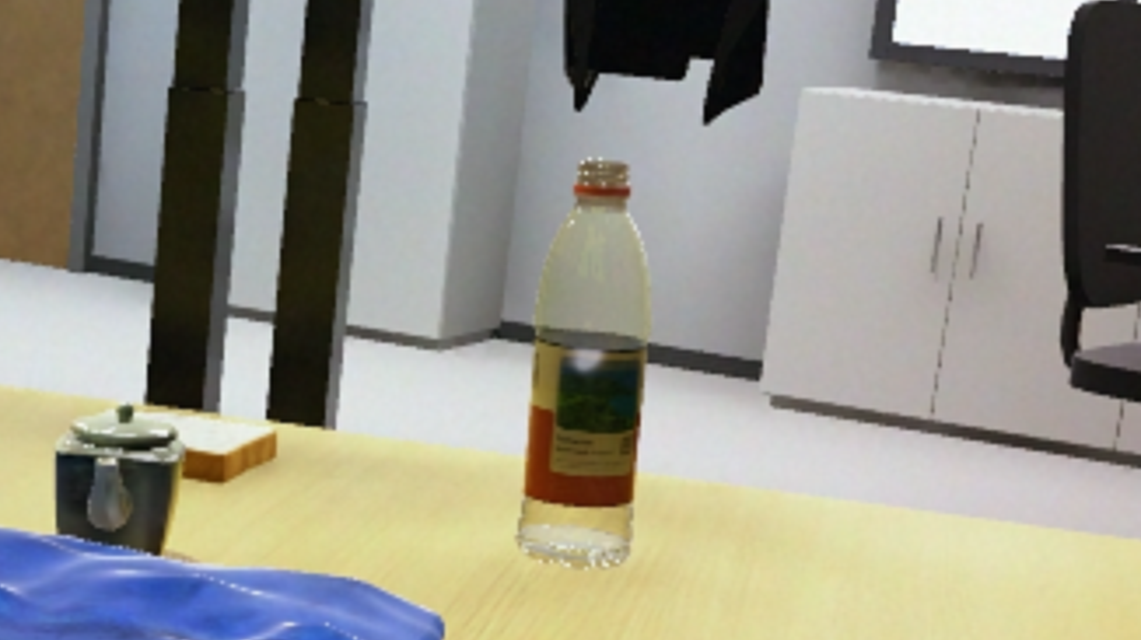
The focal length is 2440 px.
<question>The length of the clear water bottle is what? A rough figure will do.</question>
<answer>about 0.2 meters</answer>
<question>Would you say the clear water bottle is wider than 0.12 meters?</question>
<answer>no</answer>
